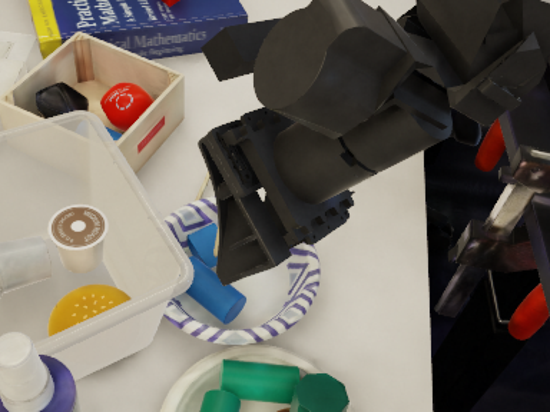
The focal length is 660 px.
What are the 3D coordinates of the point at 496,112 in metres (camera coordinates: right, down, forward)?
(0.124, -0.053, 0.375)

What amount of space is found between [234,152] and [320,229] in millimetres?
80

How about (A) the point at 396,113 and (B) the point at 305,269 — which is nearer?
(A) the point at 396,113

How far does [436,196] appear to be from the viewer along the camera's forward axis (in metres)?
1.727

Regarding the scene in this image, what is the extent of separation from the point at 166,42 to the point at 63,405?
1.646 feet

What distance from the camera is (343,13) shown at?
1.097 feet

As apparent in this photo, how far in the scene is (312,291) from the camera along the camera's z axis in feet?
1.821

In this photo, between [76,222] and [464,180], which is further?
[464,180]

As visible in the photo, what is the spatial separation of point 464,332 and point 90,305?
493 millimetres

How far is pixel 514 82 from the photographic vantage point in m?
0.360

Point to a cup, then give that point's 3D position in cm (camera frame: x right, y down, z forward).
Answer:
(73,231), at (-16.9, 2.1, 55.2)

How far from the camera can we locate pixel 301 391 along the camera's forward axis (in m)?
0.483

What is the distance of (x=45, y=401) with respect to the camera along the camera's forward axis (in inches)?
14.11

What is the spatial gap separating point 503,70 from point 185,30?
0.489m

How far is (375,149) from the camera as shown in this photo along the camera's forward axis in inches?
15.77

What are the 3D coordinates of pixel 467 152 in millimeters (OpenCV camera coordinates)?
(533, -149, 1848)

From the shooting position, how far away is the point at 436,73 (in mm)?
362

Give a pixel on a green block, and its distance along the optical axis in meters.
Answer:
(258, 388), 0.501 meters

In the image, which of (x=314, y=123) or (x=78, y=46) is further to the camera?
(x=78, y=46)
